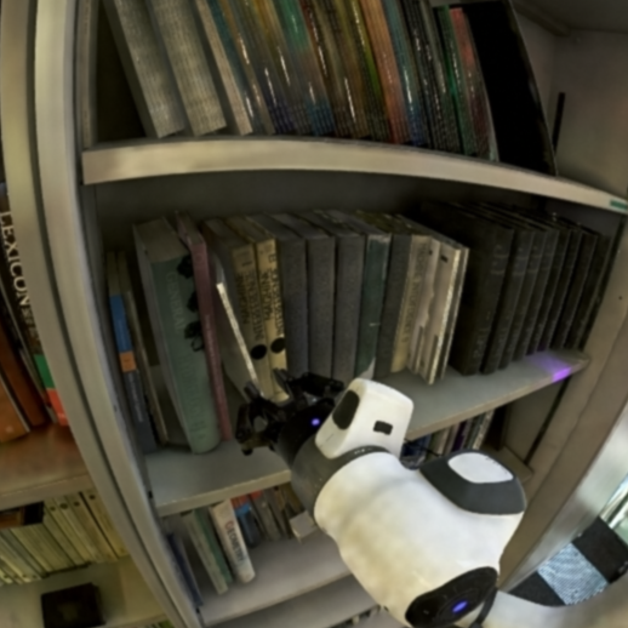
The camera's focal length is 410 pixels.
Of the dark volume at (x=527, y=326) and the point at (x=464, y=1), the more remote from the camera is the dark volume at (x=527, y=326).
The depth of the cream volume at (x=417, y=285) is sixty-five centimetres.
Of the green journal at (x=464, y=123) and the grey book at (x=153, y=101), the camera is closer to the grey book.
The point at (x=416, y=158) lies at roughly thirty-nine centimetres from the camera.
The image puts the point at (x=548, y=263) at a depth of sixty-nine centimetres.
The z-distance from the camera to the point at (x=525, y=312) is seventy-one centimetres.
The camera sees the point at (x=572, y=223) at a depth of seventy-nine centimetres.
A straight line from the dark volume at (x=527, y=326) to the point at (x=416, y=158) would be fifty-one centimetres long.
